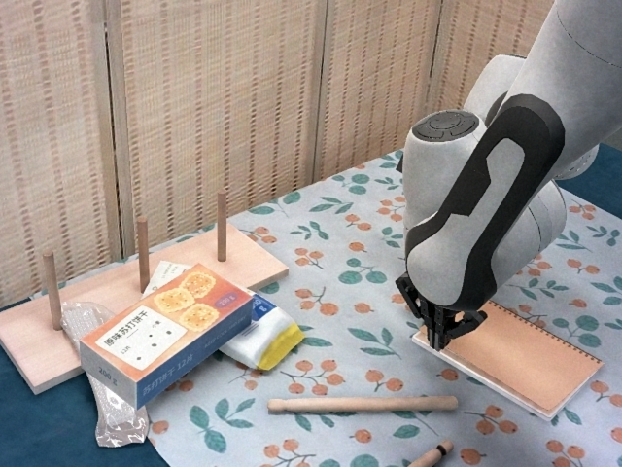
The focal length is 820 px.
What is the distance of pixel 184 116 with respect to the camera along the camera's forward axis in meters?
1.394

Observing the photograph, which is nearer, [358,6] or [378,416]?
[378,416]

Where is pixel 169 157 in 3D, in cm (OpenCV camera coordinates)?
(-24.5, -13.2, 141.0)

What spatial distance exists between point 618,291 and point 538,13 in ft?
2.405

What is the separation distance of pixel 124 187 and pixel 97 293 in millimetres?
275

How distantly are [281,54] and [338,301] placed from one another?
0.549 metres

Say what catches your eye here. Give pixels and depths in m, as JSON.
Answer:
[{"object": "clear plastic bag", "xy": [113, 411], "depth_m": 0.943}, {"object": "wooden dowel", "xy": [295, 405], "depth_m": 0.988}]

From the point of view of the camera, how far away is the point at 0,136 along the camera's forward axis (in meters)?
1.111

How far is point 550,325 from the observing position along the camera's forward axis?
3.833 feet

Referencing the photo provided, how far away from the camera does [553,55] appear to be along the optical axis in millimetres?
624

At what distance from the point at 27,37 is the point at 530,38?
3.607 ft

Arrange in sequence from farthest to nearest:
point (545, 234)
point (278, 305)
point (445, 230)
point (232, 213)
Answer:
point (232, 213)
point (278, 305)
point (545, 234)
point (445, 230)

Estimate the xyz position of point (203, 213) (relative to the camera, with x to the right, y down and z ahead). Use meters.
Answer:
(-0.203, -0.038, 1.541)

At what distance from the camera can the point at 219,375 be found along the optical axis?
1041 mm

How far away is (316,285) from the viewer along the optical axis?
3.963ft

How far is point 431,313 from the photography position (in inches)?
40.21

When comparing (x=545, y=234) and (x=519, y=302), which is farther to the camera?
(x=519, y=302)

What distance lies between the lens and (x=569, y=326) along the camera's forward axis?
116.9 cm
